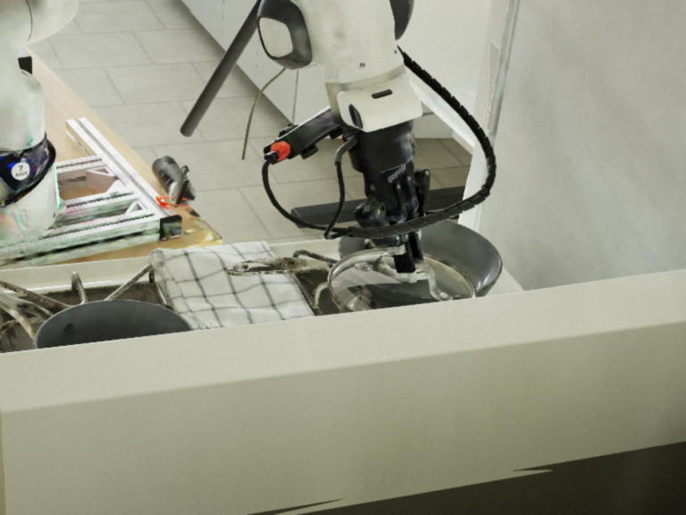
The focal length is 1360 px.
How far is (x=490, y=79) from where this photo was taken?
190.6 cm

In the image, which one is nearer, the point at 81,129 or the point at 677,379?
the point at 677,379

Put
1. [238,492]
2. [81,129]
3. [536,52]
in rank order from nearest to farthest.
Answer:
[238,492]
[536,52]
[81,129]

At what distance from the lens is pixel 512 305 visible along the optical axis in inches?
49.96

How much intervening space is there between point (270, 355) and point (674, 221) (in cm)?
57.5

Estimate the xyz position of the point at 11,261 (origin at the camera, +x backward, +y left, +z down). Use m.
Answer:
(-2.064, 0.503, 0.006)

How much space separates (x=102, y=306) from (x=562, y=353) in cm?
51.1

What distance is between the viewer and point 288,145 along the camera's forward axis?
143.4 cm

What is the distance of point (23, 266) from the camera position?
2069 millimetres

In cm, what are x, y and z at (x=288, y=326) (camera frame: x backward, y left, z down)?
(-119.6, 4.8, 6.1)

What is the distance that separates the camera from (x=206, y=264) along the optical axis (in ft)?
5.766

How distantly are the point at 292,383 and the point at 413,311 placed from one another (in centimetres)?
14.0

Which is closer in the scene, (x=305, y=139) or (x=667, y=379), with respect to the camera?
(x=667, y=379)

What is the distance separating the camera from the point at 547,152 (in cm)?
178.3

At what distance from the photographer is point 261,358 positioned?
45.96 inches

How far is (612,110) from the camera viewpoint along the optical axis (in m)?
1.627

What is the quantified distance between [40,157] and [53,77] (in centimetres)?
68.2
